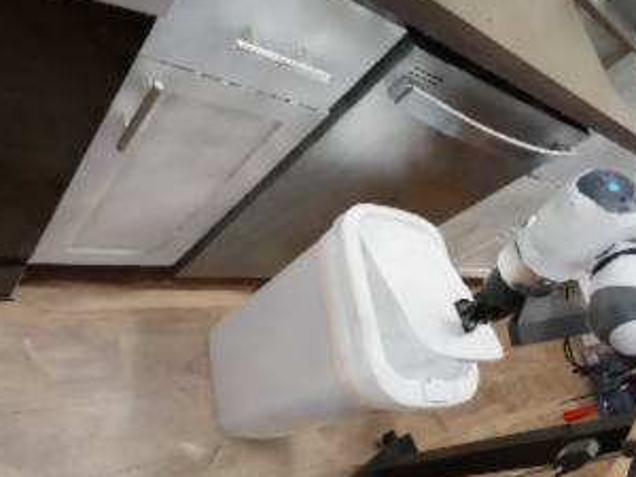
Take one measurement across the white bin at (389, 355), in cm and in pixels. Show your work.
Real span ≈ 35.6 cm
Edge pixels: (332, 226), (365, 417)
Apparent span = sqrt((365 - 332)^2 + (417 - 226)^2) = 194 px
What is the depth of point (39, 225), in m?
0.768
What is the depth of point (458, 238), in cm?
152.7
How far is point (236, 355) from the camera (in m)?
1.150
